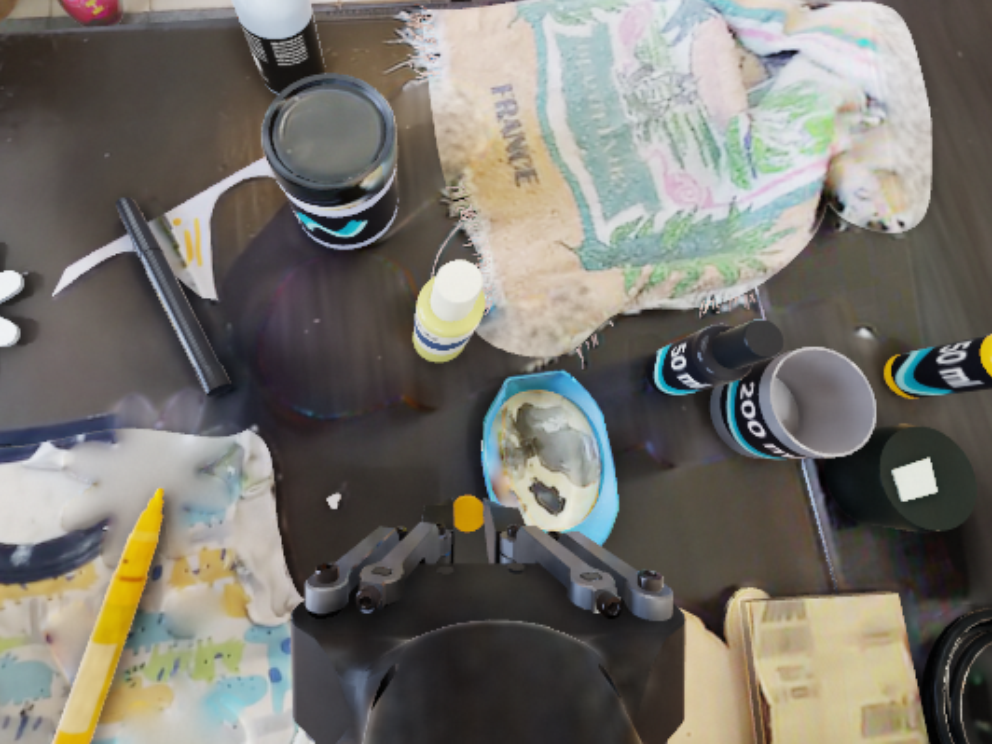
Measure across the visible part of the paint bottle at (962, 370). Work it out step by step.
Actual size ≈ 3.1 cm
Opposite edges: (958, 341), (965, 391)
Apparent size = √((965 − 958)² + (391 − 341)²) = 50 px
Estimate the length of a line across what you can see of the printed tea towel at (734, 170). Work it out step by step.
Actual size ≈ 37.3 cm
Opposite edges: (447, 191), (932, 157)
Apparent size = √((932 − 447)² + (191 − 157)²) = 486 px
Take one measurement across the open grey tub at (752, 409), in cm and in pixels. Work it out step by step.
Actual size ≈ 6.4 cm
Opposite edges: (793, 351), (793, 458)
Apparent size = 458 − 351 = 107 px
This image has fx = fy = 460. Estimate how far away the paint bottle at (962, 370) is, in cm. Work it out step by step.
Depth = focal length × actual size / apparent size = 460 × 3.1 / 50 = 28.5 cm
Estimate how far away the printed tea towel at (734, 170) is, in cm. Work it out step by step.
Depth = focal length × actual size / apparent size = 460 × 37.3 / 486 = 35.3 cm
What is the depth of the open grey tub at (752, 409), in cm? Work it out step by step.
Depth = focal length × actual size / apparent size = 460 × 6.4 / 107 = 27.5 cm
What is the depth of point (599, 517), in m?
0.268
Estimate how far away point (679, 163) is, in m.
0.342
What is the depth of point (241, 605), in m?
0.260
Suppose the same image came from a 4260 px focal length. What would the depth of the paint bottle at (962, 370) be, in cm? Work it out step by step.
Depth = focal length × actual size / apparent size = 4260 × 3.1 / 50 = 264.1 cm
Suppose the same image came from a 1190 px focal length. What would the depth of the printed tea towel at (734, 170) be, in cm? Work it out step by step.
Depth = focal length × actual size / apparent size = 1190 × 37.3 / 486 = 91.3 cm
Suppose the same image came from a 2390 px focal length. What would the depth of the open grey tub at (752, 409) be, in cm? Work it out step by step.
Depth = focal length × actual size / apparent size = 2390 × 6.4 / 107 = 143.0 cm
